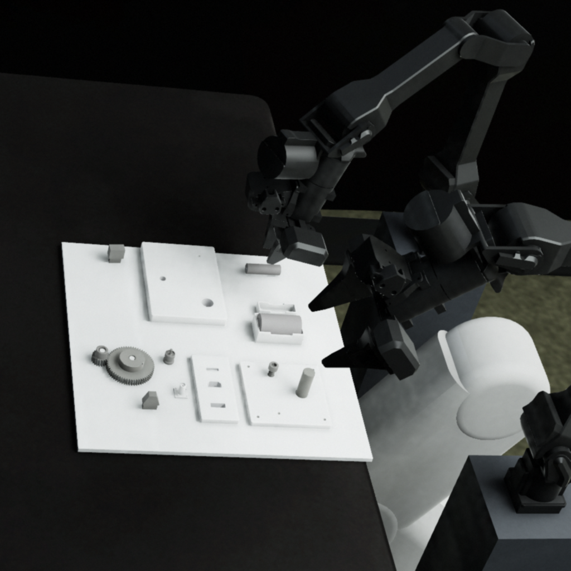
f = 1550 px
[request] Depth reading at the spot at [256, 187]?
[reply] 2.10 m
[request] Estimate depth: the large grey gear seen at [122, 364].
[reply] 2.00 m
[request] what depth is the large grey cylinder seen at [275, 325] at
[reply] 2.11 m
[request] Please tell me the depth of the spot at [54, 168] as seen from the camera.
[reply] 2.31 m
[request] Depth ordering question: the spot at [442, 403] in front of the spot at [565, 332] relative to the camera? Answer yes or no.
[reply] Yes
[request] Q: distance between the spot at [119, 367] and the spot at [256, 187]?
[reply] 0.31 m
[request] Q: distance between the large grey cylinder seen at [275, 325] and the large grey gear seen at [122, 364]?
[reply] 0.23 m
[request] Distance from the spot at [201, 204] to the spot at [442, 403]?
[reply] 0.47 m
